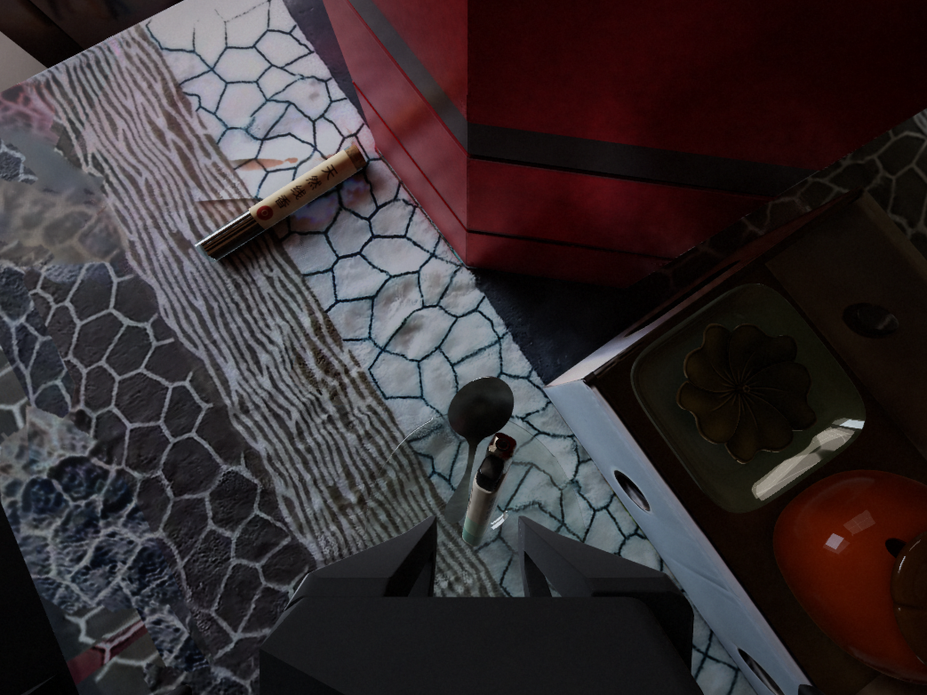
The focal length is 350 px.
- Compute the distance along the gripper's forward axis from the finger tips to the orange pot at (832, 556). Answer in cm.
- 2.5 cm
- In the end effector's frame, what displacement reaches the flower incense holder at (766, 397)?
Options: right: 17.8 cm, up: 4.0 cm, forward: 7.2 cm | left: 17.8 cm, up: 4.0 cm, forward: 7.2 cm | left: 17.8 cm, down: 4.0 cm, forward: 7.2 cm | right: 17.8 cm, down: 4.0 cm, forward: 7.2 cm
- right: 17.8 cm, up: 4.0 cm, forward: 7.2 cm
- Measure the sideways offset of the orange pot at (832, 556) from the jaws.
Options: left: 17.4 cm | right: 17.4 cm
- right: 17.4 cm
